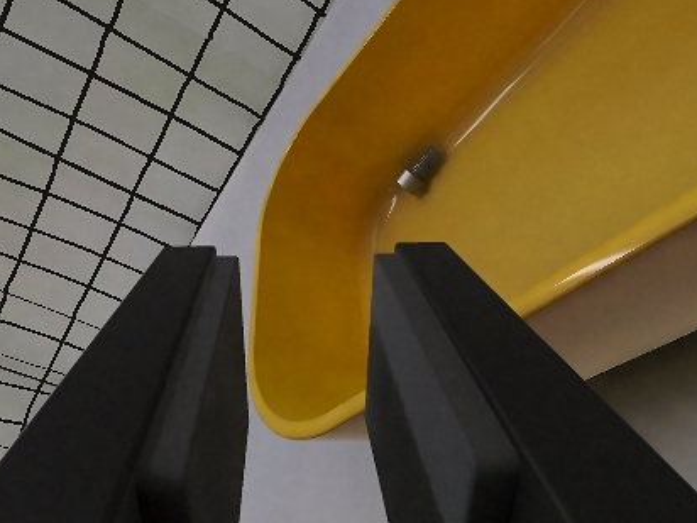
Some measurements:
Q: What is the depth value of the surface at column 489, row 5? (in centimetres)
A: 21 centimetres from the camera.
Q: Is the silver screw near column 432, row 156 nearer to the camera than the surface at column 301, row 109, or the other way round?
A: The silver screw near column 432, row 156 is nearer.
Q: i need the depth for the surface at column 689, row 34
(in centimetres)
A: Approximately 17 centimetres.
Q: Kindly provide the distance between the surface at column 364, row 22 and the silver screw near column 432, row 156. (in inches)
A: About 9 inches.
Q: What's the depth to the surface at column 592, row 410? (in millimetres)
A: The camera is 34 millimetres from the surface at column 592, row 410.
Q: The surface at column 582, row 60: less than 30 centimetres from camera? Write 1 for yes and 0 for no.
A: 1
